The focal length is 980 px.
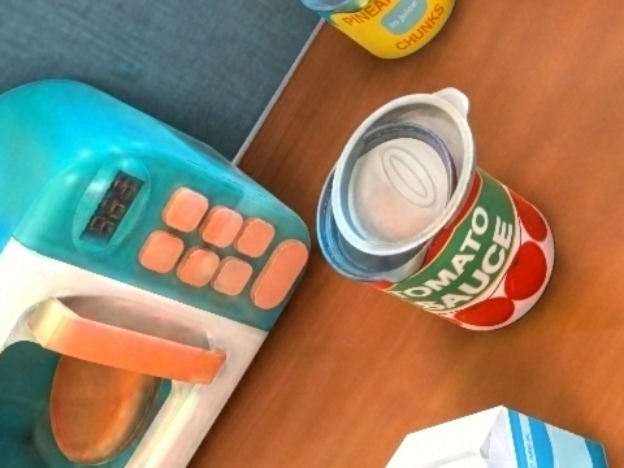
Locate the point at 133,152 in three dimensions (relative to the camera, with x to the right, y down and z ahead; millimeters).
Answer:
(-75, -34, 410)

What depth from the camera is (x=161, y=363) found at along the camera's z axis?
1.461 feet

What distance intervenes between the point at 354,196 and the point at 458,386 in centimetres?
9.8

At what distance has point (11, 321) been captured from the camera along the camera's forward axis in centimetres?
40.6

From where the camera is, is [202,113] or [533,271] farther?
[202,113]

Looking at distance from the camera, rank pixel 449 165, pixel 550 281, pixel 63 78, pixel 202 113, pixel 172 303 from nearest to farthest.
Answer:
1. pixel 449 165
2. pixel 550 281
3. pixel 172 303
4. pixel 63 78
5. pixel 202 113

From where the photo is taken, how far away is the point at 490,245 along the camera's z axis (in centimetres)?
36.9

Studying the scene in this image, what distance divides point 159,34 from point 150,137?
102 mm

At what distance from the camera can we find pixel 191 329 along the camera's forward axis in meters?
0.468

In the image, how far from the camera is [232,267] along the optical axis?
1.495 ft

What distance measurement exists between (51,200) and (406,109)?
14.7 centimetres

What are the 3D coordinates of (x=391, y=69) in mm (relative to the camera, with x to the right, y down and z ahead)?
(42, -85, 506)

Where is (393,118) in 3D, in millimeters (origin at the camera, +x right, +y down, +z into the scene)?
(32, -45, 383)

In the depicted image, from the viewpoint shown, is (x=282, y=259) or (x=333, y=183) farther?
(x=282, y=259)

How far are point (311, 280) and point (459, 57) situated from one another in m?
0.133

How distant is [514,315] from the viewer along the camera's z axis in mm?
403

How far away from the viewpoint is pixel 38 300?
40.9 cm

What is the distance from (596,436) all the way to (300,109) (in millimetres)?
254

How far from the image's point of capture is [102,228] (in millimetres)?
407

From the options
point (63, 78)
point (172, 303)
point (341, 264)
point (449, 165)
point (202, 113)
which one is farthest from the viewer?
point (202, 113)

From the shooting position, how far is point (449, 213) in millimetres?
343

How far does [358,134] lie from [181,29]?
0.177 metres
